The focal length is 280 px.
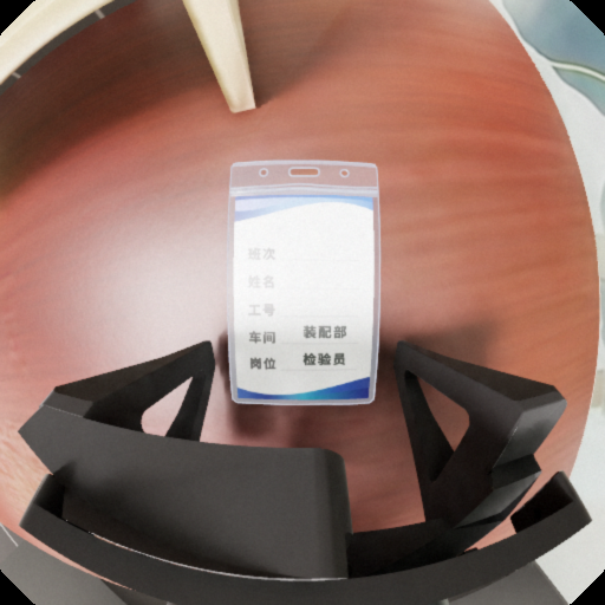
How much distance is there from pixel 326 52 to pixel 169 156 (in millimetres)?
109

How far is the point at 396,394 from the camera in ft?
0.430

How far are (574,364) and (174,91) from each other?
12.75 inches

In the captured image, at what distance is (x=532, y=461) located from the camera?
4.9cm

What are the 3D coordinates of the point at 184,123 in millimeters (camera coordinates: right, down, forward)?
(-64, -97, 120)

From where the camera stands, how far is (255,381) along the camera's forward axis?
0.128m

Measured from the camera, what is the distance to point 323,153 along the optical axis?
122 mm

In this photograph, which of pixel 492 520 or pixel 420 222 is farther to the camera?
pixel 420 222

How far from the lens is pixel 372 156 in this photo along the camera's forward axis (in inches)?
4.79

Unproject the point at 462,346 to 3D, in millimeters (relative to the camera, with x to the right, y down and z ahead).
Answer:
(85, 23, 129)

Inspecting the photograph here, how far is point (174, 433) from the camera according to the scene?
91mm

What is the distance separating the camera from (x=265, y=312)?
4.95 inches

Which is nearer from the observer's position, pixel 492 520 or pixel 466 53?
pixel 492 520

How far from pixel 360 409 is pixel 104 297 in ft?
0.494

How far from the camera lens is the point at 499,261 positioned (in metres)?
0.126

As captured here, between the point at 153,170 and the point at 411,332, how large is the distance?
0.518ft
